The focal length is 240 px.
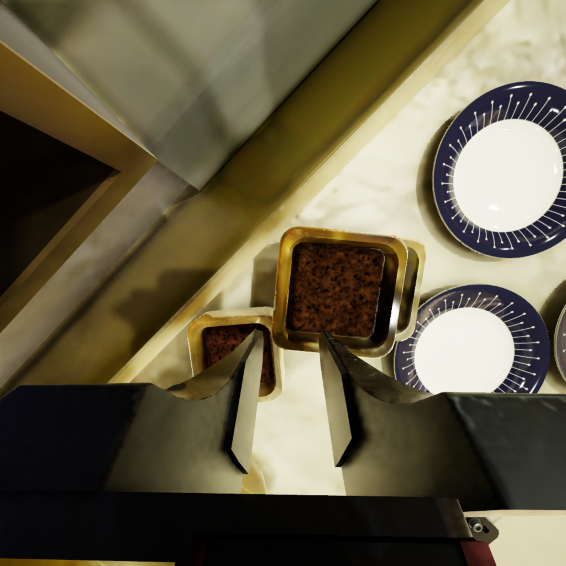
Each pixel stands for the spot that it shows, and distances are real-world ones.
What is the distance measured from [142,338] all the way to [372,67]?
18.8 centimetres

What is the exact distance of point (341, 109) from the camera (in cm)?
12.4

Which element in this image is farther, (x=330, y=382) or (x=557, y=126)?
(x=557, y=126)

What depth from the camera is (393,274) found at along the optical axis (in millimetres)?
177

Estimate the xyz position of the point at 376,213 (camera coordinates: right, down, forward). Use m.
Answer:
(0.092, -0.069, 0.242)

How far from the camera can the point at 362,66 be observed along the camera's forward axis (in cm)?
12.2

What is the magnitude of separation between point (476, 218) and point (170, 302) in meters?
0.279

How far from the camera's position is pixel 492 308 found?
0.793 ft

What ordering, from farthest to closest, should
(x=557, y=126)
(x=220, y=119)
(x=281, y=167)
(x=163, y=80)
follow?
(x=557, y=126) > (x=281, y=167) > (x=220, y=119) > (x=163, y=80)

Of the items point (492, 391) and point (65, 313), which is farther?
point (492, 391)

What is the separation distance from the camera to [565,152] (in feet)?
0.738

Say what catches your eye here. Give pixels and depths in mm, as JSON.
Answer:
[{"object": "small square container", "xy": [321, 285], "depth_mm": 184}]

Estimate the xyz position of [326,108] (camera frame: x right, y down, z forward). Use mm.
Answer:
(22, -89, 124)

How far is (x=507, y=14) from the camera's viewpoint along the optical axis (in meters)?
0.220

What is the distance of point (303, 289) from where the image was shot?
0.611ft

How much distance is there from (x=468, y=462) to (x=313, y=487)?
1.075 feet

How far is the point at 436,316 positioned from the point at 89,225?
277mm

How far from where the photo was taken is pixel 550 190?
233 millimetres
